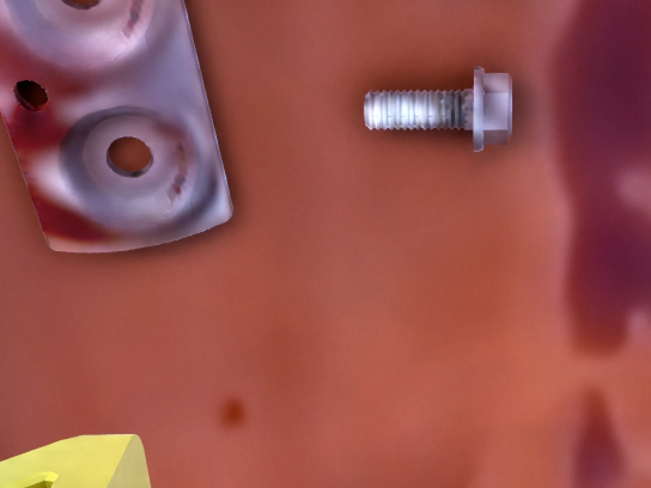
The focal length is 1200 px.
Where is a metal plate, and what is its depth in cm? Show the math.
Location: (79, 60)
Edge pixels: (72, 1), (131, 249)
Size in the image = sqrt((131 - 72)^2 + (249 - 1)^2) = 255 px
Physical size: about 3.7 cm
Distance = focal length * physical size / size in the image = 1200 * 3.7 / 255 = 17.4 cm
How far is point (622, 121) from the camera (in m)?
0.188
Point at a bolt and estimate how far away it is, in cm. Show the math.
Location: (494, 120)
Edge pixels: (363, 108), (511, 108)
Size in the image = 511 - 363 = 148 px
Physical size: about 2.2 cm
Distance = focal length * physical size / size in the image = 1200 * 2.2 / 148 = 17.8 cm
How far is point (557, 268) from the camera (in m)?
0.203
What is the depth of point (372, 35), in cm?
17.6
